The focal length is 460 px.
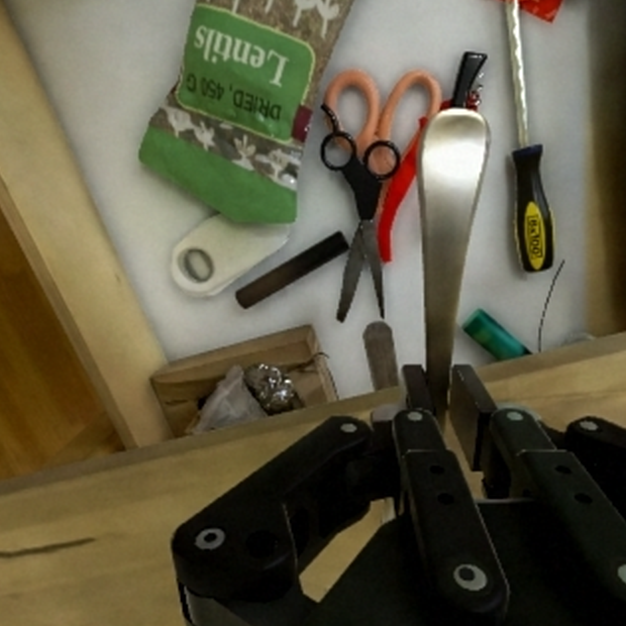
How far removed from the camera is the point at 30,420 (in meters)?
1.30

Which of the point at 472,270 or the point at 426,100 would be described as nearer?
the point at 426,100

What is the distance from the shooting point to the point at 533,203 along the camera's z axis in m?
0.35

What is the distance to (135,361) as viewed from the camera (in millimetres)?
389

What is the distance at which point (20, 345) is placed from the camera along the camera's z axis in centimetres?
124.4

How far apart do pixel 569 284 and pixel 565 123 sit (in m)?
0.12

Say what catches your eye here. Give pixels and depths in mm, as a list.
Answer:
- metal spoon [448,133]: 144 mm
- pink-handled scissors [399,183]: 369 mm
- yellow black screwdriver [529,201]: 356 mm

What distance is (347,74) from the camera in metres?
0.36

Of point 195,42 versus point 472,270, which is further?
point 472,270

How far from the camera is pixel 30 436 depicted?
1317mm

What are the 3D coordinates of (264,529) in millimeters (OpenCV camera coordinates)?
(-9, 41, 82)

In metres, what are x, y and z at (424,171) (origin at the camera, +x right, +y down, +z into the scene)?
(0.035, -0.042, 0.146)

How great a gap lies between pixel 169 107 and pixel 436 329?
0.30 m

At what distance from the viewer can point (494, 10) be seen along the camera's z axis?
349 mm

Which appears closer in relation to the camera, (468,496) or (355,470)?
(468,496)

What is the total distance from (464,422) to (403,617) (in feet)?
0.28

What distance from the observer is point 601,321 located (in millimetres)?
395

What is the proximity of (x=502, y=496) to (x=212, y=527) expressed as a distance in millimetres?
81
